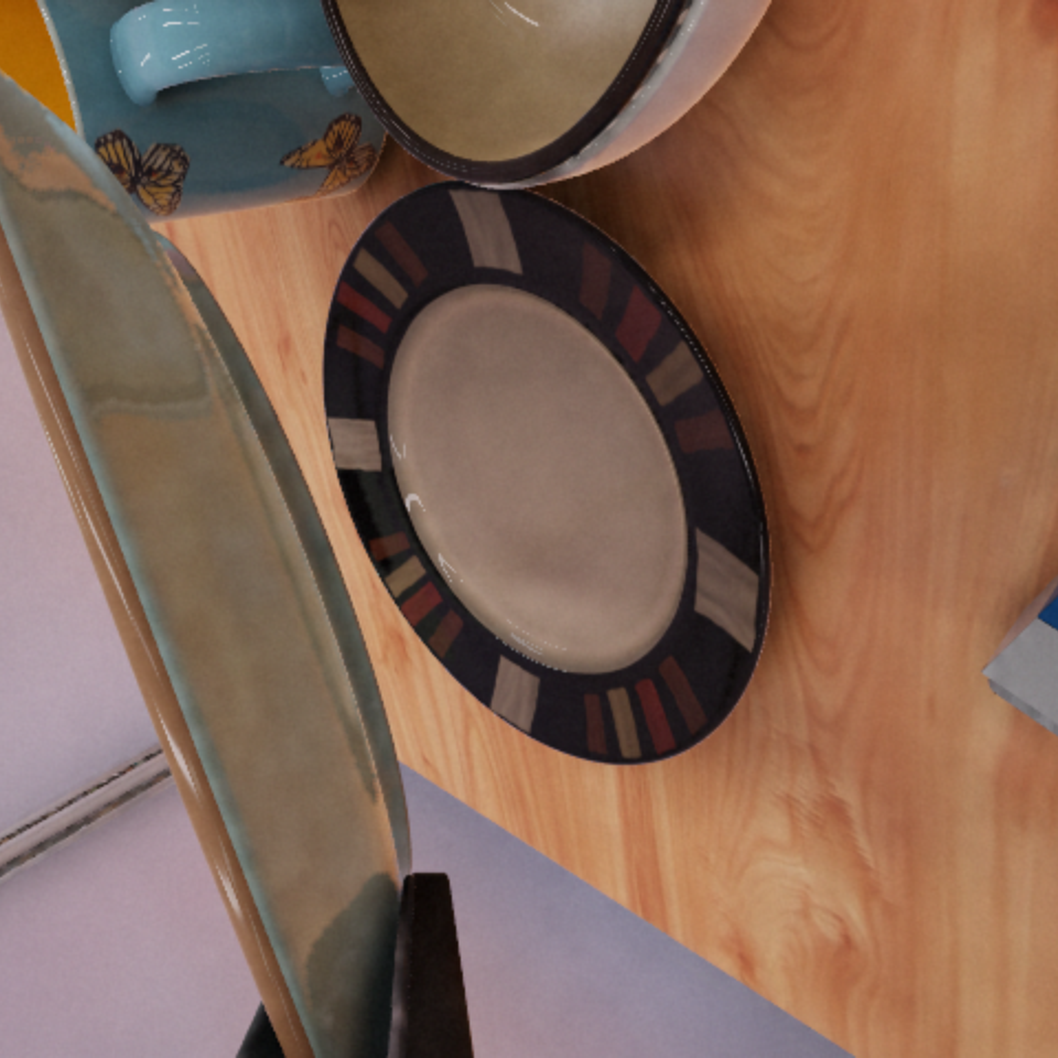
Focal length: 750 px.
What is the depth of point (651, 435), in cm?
23.8
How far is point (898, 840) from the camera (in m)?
0.239
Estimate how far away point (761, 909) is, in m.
0.300
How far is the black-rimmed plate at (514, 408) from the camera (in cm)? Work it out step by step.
Real span ≈ 21.3 cm
Edge pixels: (407, 194), (686, 751)
Span in pixels = √((686 − 407)² + (751 − 194)²) = 623 px
Distance from the camera = focal length × real span / span in pixels = 750 × 21.3 / 623 = 25.6 cm
